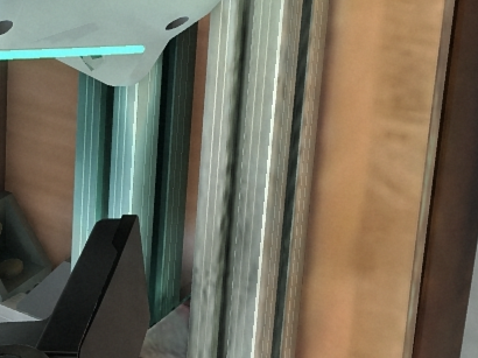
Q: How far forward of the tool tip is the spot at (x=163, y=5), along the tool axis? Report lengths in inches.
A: About 8.7 inches
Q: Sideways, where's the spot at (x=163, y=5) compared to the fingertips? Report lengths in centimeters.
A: 6.9 centimeters to the left
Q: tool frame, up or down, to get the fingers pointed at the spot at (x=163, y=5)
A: Down
